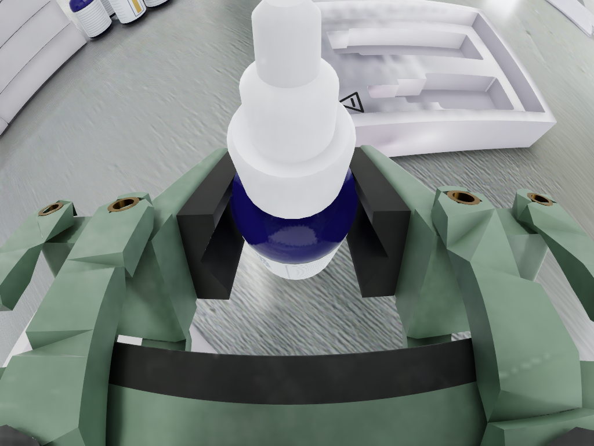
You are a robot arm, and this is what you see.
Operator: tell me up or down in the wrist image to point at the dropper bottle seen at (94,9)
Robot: up
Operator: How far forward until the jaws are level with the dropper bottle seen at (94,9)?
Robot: 19.5 cm
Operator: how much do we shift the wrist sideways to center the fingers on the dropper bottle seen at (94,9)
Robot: left by 21.7 cm
